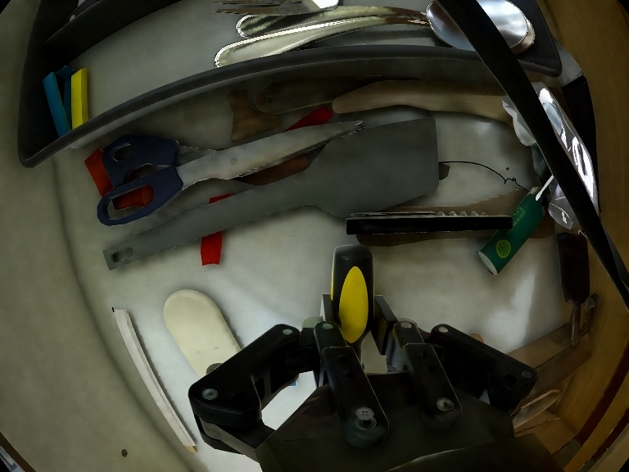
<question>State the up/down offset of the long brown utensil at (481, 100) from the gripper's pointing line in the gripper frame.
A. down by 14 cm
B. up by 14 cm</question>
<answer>B. up by 14 cm</answer>
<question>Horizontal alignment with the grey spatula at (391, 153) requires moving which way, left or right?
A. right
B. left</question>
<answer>A. right</answer>
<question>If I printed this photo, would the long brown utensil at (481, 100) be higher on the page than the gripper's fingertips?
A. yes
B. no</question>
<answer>A. yes</answer>
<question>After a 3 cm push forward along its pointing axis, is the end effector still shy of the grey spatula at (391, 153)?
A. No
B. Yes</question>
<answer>A. No</answer>
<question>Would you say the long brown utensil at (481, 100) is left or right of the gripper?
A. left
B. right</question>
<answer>B. right</answer>
